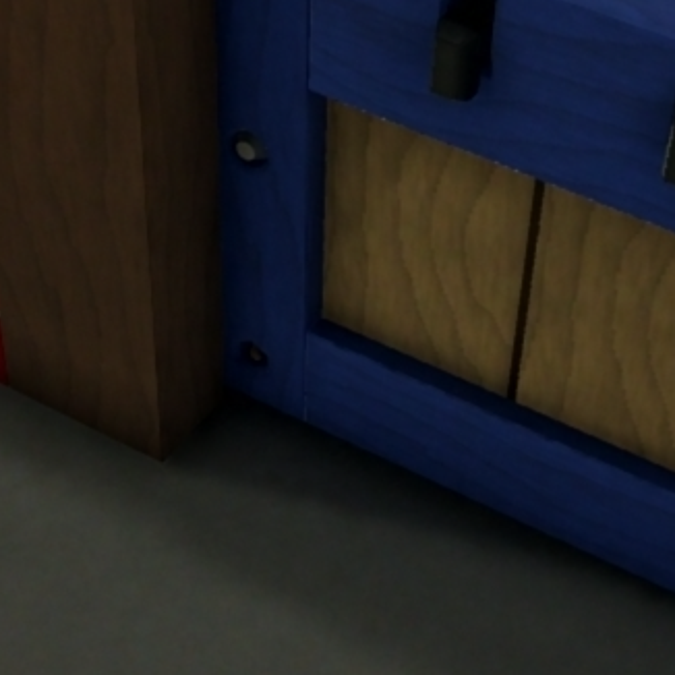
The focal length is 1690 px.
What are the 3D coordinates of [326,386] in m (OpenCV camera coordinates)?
(-0.002, 0.007, 0.234)

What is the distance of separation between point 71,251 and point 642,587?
0.09 meters

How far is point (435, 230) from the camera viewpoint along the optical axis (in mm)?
210

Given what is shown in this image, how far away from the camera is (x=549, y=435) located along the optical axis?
21.6cm

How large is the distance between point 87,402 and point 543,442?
0.07m

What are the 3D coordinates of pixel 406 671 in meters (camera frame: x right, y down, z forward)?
(0.009, 0.042, 0.215)

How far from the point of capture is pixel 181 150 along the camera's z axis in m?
0.21

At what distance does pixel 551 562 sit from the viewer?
228mm

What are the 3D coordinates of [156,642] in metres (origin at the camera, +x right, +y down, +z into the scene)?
(-0.023, 0.039, 0.217)

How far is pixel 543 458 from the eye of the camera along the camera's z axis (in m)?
0.22

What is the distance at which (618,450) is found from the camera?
0.21 meters

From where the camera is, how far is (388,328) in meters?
0.23

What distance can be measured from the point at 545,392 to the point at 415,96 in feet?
0.15

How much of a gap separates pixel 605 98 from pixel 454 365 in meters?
0.06

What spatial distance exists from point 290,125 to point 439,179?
1.9 centimetres

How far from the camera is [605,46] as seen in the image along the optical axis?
17.3 centimetres

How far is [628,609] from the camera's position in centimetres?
22.2

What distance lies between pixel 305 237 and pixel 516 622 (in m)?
0.06
